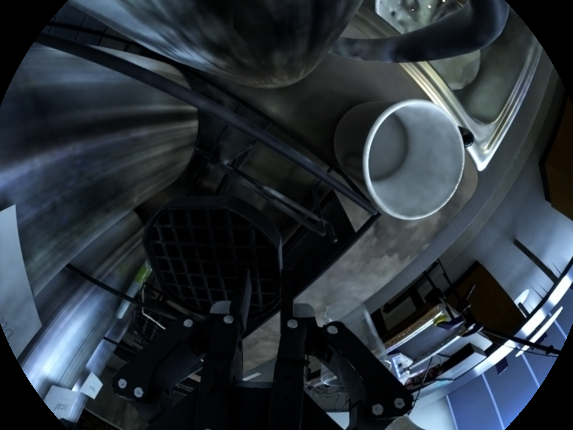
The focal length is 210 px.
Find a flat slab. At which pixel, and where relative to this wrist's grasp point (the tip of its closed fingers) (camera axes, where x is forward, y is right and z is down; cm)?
(436, 385), offset (47.3, 75.8, 80.5)

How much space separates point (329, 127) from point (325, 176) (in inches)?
5.15

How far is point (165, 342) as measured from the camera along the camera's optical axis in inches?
3.00

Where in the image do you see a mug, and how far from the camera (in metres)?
(411, 160), 0.184 metres

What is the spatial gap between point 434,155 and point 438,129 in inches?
1.08

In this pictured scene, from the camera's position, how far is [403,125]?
18.1cm

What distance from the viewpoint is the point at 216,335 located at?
85mm

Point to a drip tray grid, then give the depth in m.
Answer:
(256, 245), 0.134 m

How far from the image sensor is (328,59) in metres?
0.17

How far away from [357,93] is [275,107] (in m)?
0.09

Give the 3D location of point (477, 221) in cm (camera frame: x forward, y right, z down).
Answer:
(114.6, 145.4, 4.9)

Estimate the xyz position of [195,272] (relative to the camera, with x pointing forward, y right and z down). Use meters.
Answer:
(0.147, -0.070, 0.044)

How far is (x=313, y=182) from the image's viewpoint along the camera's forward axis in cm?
22.3

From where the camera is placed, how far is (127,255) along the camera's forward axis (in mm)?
193

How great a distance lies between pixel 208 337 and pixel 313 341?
0.05 m

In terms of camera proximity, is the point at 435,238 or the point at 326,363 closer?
the point at 326,363

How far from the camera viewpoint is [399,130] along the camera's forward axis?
7.29 inches

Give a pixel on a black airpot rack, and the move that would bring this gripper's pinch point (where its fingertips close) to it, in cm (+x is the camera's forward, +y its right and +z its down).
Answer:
(323, 245), offset (3.6, 4.4, -1.7)

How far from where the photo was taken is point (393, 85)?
171 mm

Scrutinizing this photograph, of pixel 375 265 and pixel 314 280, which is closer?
pixel 314 280

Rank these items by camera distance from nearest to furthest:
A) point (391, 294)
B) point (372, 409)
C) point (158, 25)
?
point (158, 25), point (372, 409), point (391, 294)
